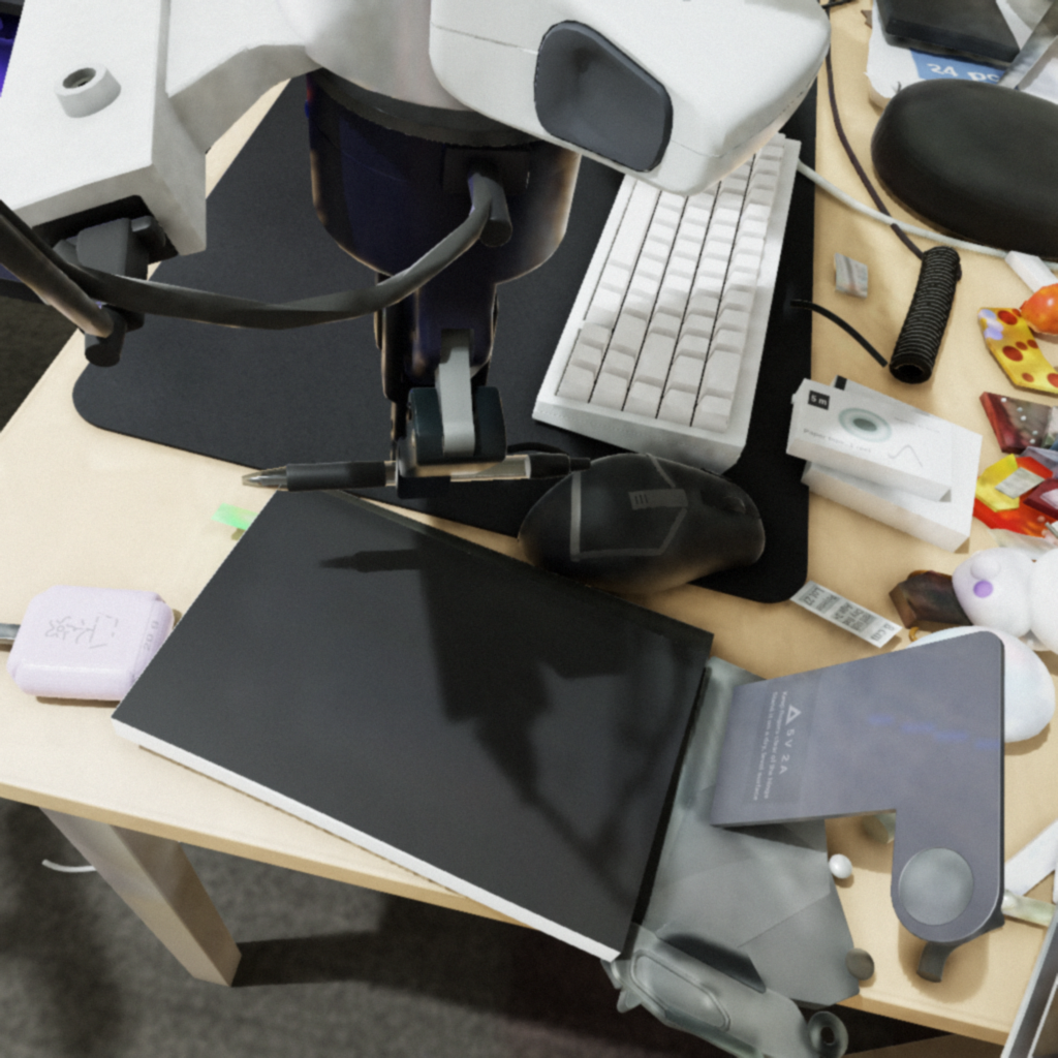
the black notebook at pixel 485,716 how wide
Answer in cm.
14
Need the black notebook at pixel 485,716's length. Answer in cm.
22
